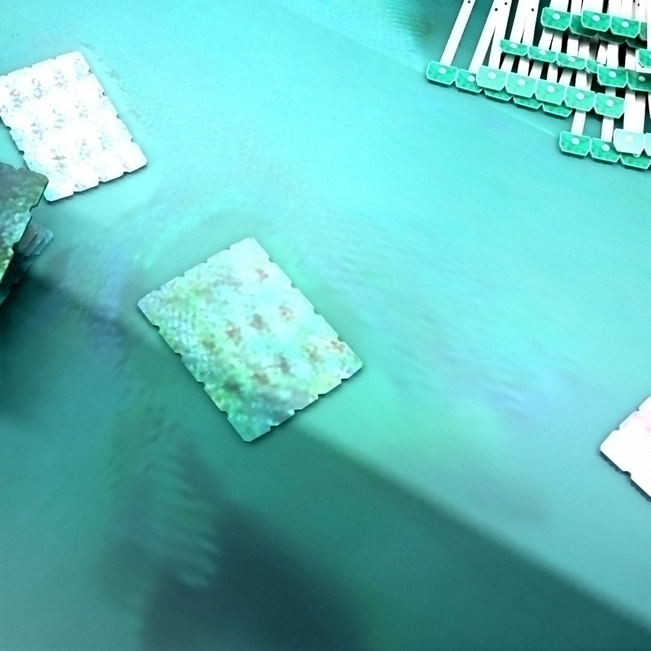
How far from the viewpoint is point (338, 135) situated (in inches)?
37.58

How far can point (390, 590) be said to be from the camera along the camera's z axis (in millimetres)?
742

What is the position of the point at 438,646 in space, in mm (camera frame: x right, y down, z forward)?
(80, 226, 724)

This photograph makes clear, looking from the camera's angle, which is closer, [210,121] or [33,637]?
[33,637]

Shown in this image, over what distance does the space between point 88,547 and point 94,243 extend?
267mm

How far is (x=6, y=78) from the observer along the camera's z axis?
0.955 meters

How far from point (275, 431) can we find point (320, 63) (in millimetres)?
394

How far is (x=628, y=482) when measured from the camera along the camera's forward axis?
79.8cm

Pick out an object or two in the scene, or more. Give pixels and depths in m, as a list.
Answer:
- rectangular board panel (41, 100): 0.944 m
- pale green board panel (280, 335): 0.838 m

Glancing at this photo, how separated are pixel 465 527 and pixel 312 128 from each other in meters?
0.402

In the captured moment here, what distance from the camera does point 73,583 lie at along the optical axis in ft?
2.388

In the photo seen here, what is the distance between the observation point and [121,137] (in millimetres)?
929

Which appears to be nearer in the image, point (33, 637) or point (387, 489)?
point (33, 637)

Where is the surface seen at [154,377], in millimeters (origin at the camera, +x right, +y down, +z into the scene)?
(-135, 41, 814)

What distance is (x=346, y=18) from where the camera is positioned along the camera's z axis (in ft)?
3.387

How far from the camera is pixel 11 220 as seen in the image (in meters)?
0.801

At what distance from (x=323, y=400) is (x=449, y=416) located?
0.100m

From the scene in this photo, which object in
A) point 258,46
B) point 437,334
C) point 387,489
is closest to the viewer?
point 387,489
